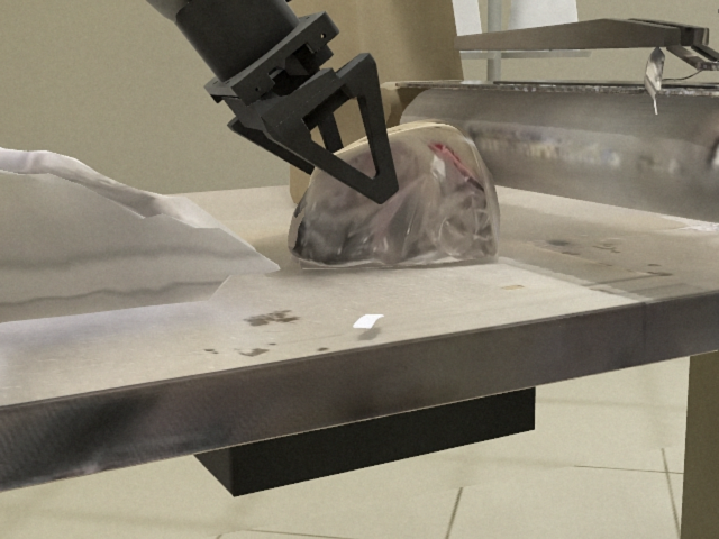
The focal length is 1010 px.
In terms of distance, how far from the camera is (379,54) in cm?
69.1

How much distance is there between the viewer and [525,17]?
97.7cm

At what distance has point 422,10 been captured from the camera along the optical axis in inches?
27.86

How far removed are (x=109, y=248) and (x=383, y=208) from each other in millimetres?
172

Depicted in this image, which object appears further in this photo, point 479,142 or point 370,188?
point 479,142

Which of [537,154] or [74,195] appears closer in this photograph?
[74,195]

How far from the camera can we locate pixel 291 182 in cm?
82.9

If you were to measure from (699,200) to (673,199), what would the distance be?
0.052 feet

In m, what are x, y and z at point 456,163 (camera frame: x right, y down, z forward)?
(0.057, -0.062, 0.587)

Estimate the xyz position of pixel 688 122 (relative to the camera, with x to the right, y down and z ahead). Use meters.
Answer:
(0.150, -0.067, 0.459)

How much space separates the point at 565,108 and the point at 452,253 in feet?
0.353

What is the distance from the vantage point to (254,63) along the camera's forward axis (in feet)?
1.775

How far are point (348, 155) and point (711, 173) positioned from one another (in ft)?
0.678

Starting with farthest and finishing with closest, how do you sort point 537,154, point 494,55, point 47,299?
point 494,55 → point 537,154 → point 47,299

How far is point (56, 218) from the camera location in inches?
18.10

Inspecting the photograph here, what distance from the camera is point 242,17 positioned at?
21.12 inches

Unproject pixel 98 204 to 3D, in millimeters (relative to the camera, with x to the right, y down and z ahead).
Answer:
(-124, -31, 476)

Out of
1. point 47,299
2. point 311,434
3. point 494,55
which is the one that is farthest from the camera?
point 494,55

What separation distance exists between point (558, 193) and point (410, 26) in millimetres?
206

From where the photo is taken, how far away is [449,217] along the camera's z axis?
59.0 cm

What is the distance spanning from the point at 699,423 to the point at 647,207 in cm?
57.2

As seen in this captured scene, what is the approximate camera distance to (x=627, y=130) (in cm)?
49.0
